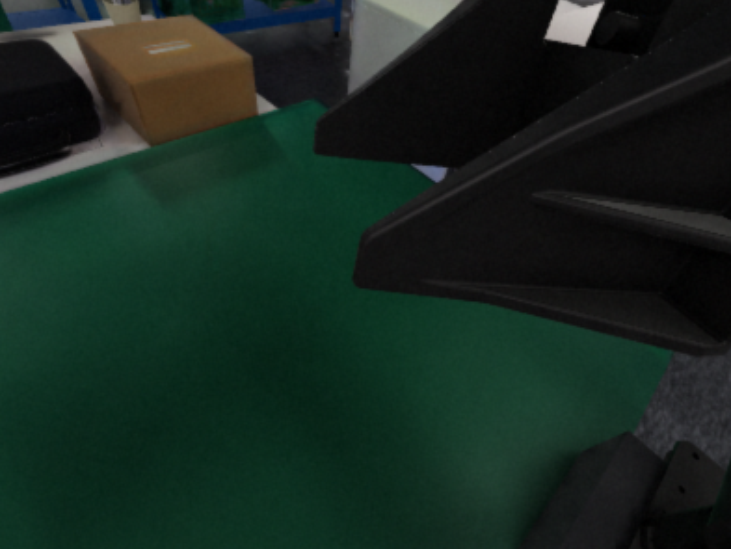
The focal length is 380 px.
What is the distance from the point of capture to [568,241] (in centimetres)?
7.4

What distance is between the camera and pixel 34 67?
0.603 m

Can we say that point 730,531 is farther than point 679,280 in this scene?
Yes

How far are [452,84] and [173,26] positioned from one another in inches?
31.54

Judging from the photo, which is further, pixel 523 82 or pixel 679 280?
pixel 523 82

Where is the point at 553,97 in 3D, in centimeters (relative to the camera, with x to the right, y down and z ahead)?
(6.7, -6.3, 12.9)

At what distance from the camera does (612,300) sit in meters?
0.082

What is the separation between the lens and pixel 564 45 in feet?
0.407

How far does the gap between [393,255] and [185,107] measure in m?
0.720

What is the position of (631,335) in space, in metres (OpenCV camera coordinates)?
(0.055, 0.012, 0.076)

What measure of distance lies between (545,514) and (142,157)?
0.738 metres

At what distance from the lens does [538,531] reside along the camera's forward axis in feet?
1.138

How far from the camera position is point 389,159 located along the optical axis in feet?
0.465

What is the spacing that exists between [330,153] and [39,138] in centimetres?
70.4

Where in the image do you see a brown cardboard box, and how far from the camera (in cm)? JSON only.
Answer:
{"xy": [164, 56], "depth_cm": 63.6}

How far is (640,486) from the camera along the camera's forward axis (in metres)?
0.323

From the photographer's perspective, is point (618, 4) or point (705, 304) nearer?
point (705, 304)

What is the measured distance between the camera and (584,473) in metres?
0.361
